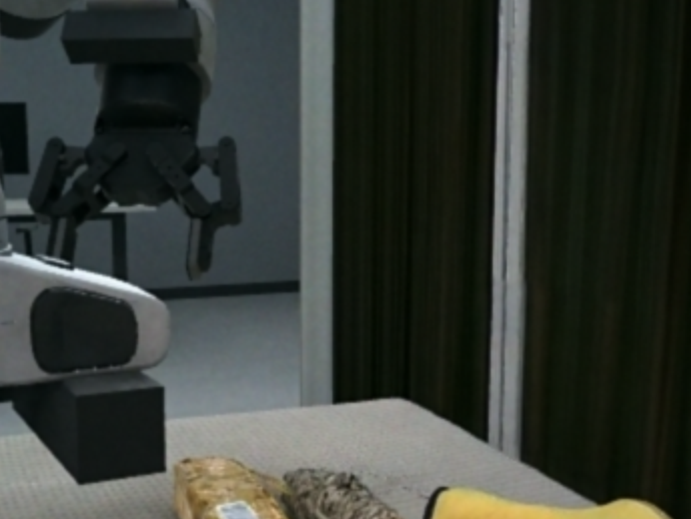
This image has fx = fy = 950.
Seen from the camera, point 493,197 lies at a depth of 1.05 m.
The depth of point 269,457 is 0.84 m.
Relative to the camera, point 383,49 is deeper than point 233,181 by 0.63 m.
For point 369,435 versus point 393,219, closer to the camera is point 369,435.
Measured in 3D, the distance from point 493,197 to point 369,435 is 0.31 m.
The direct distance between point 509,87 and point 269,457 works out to 0.45 m.
